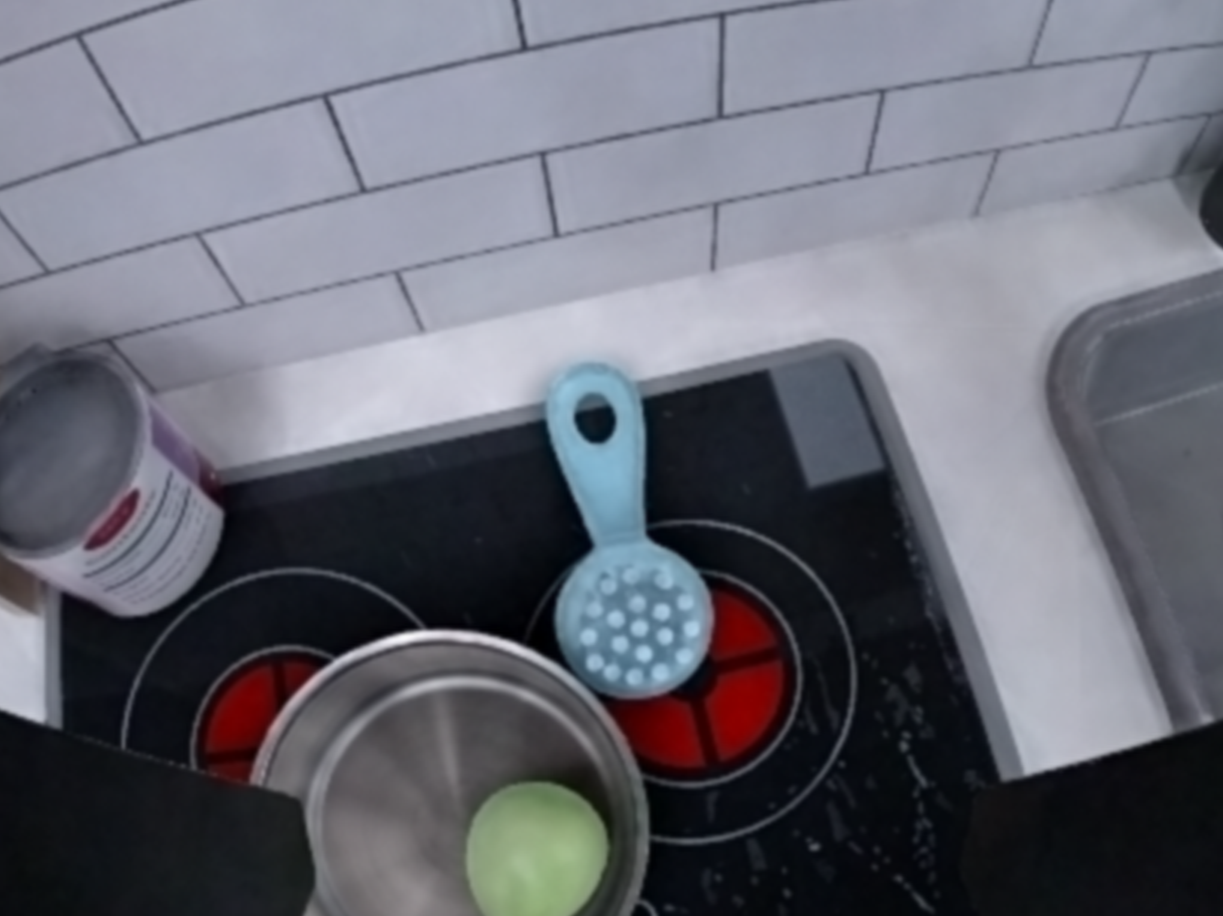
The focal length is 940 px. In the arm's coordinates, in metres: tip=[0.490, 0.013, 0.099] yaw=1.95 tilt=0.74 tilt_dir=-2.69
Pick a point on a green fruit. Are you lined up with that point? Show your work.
Green fruit: pixel (540, 860)
Going straight down, the gripper lands at: (657, 851)
Gap right in the picture ≈ -0.025 m
Gap up in the picture ≈ -0.002 m
Picture right, in the arm's axes = (cos(yaw), sin(yaw)) = (cos(1.95), sin(1.95)) = (-0.370, 0.929)
Picture up, in the arm's axes = (-sin(yaw), cos(yaw)) = (-0.929, -0.370)
Move = gap right × picture right + gap up × picture up = -0.025 × (-0.370, 0.929) + (-0.002) × (-0.929, -0.370) = (0.011, -0.022) m
Goal = tip + move = (0.490, 0.013) + (0.011, -0.022) = (0.501, -0.009) m
Distance to move = √(0.011² + (-0.022)²) = 0.025 m
Lined up (within 0.02 m)? 0.025 ≥ 0.02, so no
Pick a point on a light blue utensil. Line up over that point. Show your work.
Light blue utensil: pixel (659, 611)
Going straight down, the gripper lands at: (657, 851)
Gap right in the picture ≈ 0.002 m
Gap up in the picture ≈ 0.061 m
Picture right, in the arm's axes = (cos(yaw), sin(yaw)) = (cos(1.95), sin(1.95)) = (-0.370, 0.929)
Picture up, in the arm's axes = (-sin(yaw), cos(yaw)) = (-0.929, -0.370)
Move = gap right × picture right + gap up × picture up = 0.002 × (-0.370, 0.929) + 0.061 × (-0.929, -0.370) = (-0.057, -0.021) m
Goal = tip + move = (0.490, 0.013) + (-0.057, -0.021) = (0.433, -0.008) m
Distance to move = √((-0.057)² + (-0.021)²) = 0.061 m
Lined up before the move (within 0.02 m)? 0.061 ≥ 0.02, so no
